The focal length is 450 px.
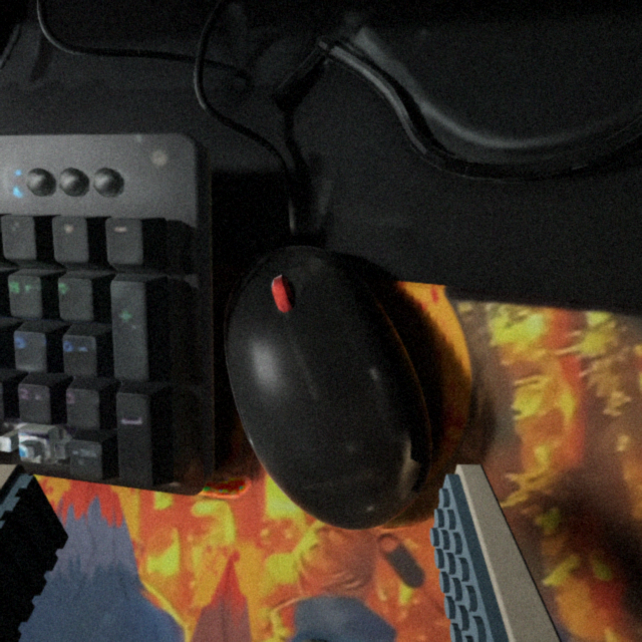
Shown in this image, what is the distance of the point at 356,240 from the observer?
0.179 metres

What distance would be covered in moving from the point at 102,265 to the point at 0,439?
85mm

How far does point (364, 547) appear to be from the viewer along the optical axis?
0.558 ft

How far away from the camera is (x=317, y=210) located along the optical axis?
0.596 feet

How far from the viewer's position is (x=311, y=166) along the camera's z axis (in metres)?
0.183

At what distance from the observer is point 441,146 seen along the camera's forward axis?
6.87 inches

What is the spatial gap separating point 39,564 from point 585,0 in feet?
0.775

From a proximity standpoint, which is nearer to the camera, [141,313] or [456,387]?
[141,313]

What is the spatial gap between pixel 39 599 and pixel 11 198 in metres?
0.164

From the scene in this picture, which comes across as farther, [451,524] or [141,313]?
[141,313]

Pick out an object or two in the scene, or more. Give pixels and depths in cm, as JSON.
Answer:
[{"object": "black mouse", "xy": [362, 423], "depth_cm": 14.2}, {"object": "mouse cable", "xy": [201, 53], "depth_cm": 16.1}, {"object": "thin cable", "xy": [60, 45], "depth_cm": 15.0}, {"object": "black cable", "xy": [334, 53], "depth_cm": 17.7}]

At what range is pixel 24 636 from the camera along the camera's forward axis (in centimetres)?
19.2

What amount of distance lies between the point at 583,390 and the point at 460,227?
0.239ft

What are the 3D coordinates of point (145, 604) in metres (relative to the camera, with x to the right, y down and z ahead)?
(-0.071, 0.115, 0.184)

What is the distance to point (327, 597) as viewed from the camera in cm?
17.2

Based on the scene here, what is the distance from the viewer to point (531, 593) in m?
0.061

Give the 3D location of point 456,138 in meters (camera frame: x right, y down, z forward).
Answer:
(0.052, -0.070, 0.174)
